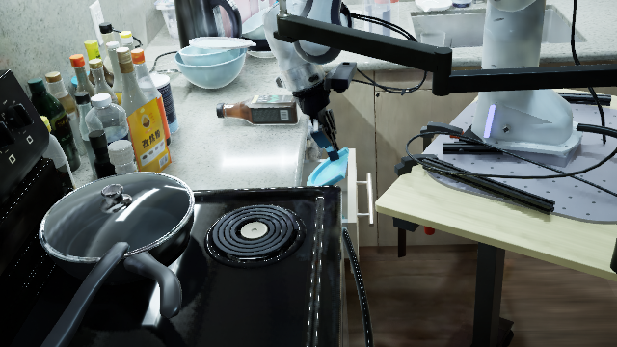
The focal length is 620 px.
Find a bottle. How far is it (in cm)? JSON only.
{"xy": [257, 115], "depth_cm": 158.9}
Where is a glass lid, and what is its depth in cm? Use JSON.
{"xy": [112, 199], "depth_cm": 105.4}
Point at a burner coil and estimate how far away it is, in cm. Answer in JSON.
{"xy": [257, 239], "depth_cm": 110.5}
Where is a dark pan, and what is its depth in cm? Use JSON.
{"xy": [63, 328], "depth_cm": 81.6}
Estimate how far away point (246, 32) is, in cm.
196.6
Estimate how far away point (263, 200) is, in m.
1.222
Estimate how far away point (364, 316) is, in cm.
102.3
